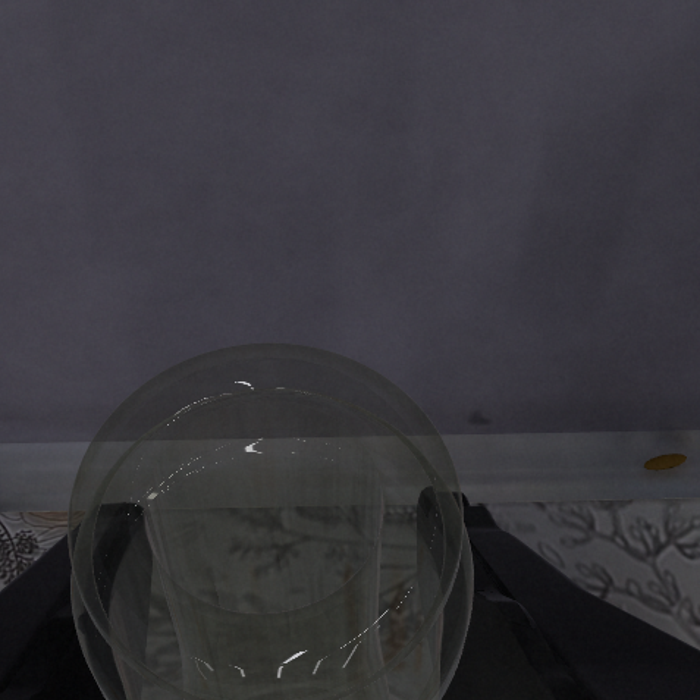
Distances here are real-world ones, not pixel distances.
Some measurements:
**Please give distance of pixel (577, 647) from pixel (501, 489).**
Looks like 37.6 cm.

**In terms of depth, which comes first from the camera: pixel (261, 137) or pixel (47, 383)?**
Pixel (261, 137) is nearer the lens.

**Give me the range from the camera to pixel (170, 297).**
Pixel (170, 297) sits about 39.9 cm away.

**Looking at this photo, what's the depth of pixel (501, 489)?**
Pixel (501, 489) sits about 46.4 cm away.

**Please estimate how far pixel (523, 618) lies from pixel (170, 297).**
Just about 31.3 cm.

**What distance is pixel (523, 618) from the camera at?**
I'd say 9.8 cm.

